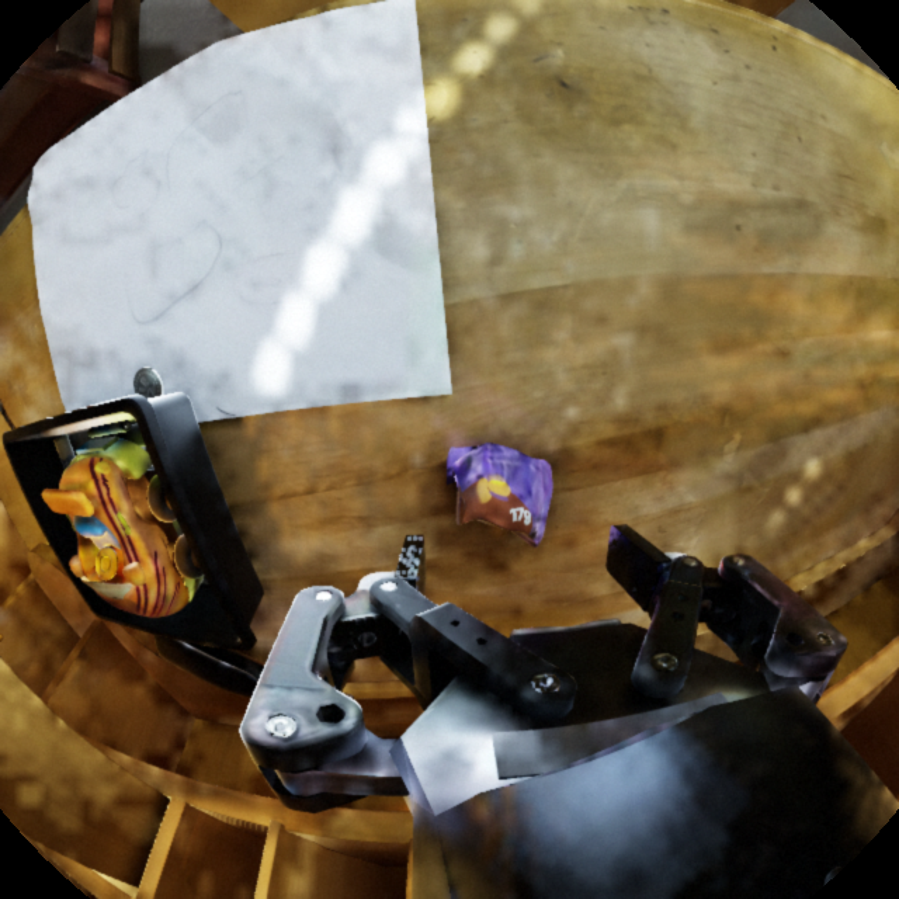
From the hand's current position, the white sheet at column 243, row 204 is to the left.
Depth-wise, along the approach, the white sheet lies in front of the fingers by 1.6 centimetres.
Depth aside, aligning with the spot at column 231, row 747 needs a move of 26.9 centimetres left and 31.4 centimetres down.
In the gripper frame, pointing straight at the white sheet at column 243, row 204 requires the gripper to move up.
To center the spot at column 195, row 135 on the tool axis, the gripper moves 15.9 centimetres left and 20.5 centimetres up.
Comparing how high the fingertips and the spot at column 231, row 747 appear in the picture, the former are higher.
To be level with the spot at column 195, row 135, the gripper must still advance 0.8 centimetres.
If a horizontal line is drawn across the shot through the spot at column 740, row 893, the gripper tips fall above it.
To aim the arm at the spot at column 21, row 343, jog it 35.7 centimetres left and 11.9 centimetres up.
